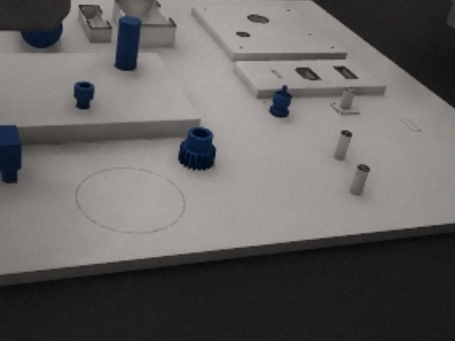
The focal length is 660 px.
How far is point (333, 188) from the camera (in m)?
0.410
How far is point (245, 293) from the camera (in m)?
0.333
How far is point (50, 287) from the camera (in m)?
0.318
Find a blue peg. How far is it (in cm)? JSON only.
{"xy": [127, 52], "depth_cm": 47.5}
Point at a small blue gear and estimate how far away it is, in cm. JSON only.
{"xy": [193, 145], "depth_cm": 40.2}
